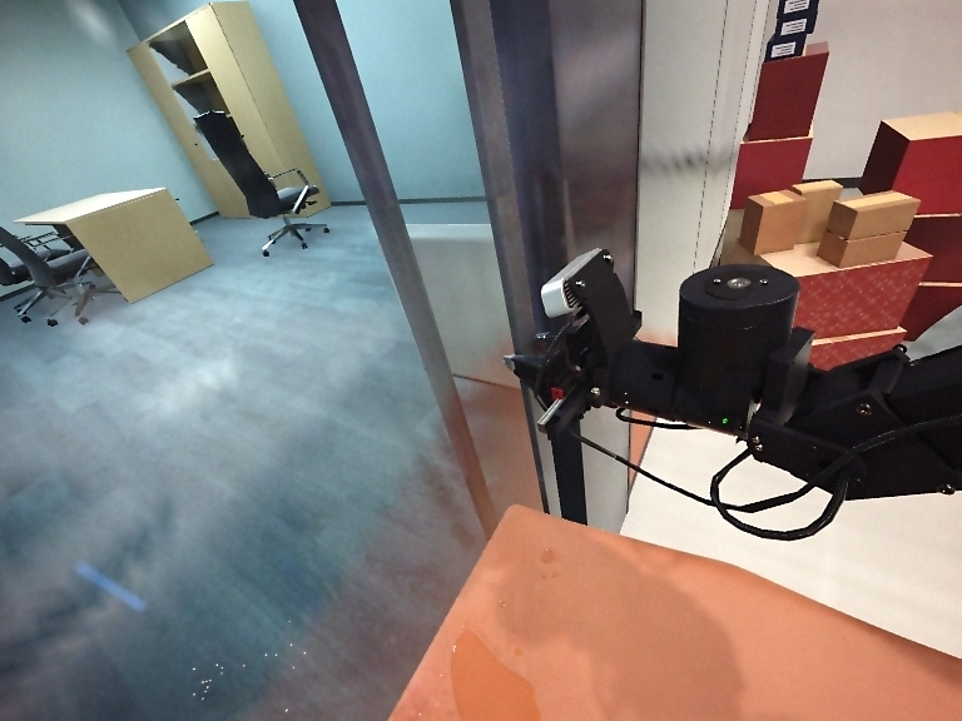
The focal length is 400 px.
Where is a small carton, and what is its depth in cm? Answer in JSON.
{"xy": [861, 213], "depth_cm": 100.1}
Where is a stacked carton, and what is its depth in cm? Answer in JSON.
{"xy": [775, 114], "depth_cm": 125.6}
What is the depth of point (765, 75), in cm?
121.6
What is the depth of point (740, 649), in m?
0.32
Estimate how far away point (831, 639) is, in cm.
31.3
